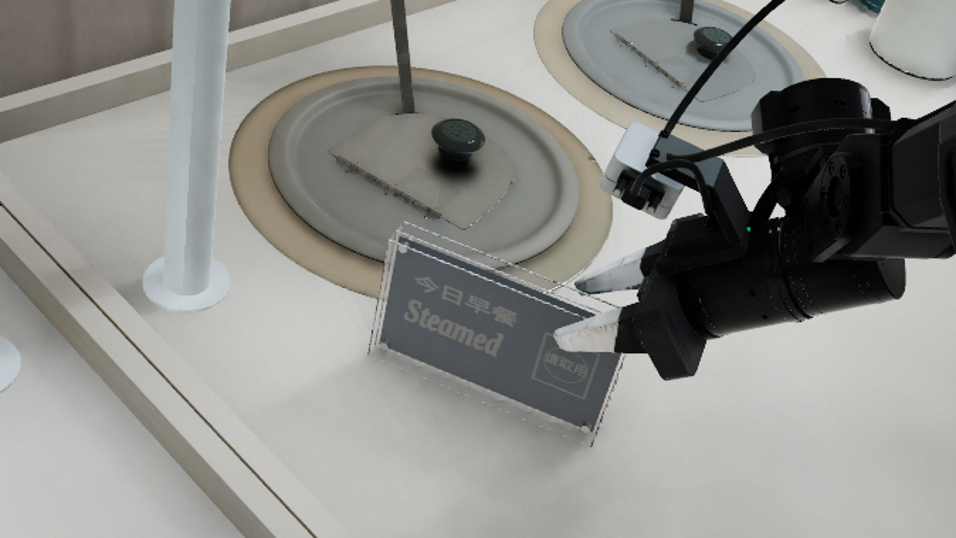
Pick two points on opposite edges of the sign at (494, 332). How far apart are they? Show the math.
Actual size ≈ 16.1 cm
Edge pixels: (380, 286), (616, 381)
Size in pixels = sqrt((616 - 380)^2 + (381 - 286)^2) = 254 px
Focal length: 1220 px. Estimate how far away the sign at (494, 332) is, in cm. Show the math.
Depth = focal length * actual size / size in pixels = 1220 * 16.1 / 254 = 77.3 cm
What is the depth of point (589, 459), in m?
0.785
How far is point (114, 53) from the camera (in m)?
0.960
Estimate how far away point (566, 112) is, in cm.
108.9
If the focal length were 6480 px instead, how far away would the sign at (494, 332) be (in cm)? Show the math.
Depth = focal length * actual size / size in pixels = 6480 * 16.1 / 254 = 410.7 cm
